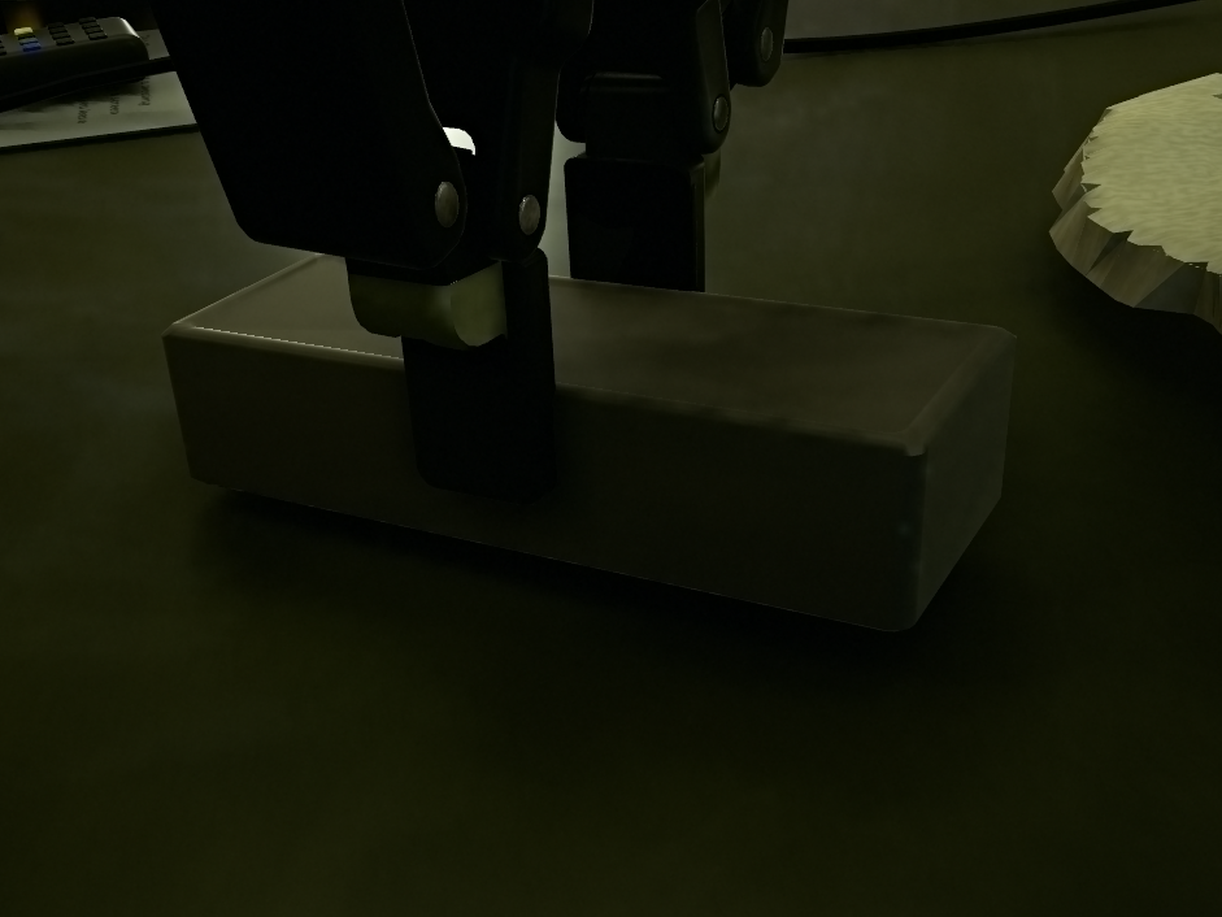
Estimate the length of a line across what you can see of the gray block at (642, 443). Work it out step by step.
Real span ≈ 13.2 cm
Opposite edges: (172, 390), (1002, 485)
Span in pixels = √((1002 - 172)² + (485 - 390)²) = 835 px
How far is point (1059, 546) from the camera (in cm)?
23.4
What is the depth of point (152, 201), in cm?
41.0
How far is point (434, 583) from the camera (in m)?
0.235
